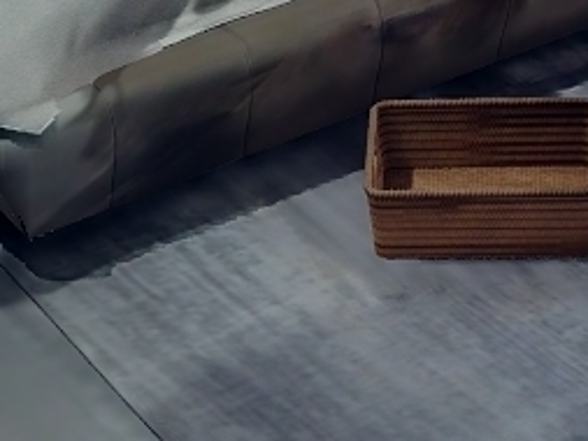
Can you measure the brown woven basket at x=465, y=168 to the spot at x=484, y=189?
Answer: 0.26m
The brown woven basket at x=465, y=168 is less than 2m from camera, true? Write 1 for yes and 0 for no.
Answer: 0
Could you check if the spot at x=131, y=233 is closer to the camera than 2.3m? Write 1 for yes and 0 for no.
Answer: 0
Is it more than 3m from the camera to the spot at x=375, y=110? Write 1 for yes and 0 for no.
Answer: 1
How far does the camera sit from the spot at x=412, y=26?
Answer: 4.62m
